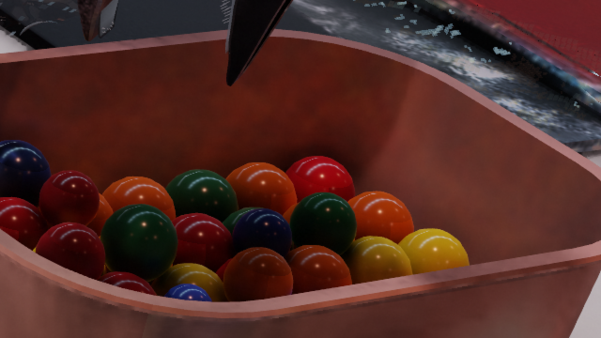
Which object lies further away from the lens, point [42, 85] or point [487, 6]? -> My answer is point [487, 6].
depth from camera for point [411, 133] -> Depth: 1.064 m.
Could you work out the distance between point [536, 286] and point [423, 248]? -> 0.047 m
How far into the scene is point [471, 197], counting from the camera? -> 1.052 m or so.
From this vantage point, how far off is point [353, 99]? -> It's 1.068 m away.
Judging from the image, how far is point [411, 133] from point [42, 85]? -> Roughly 0.095 m in a straight line.
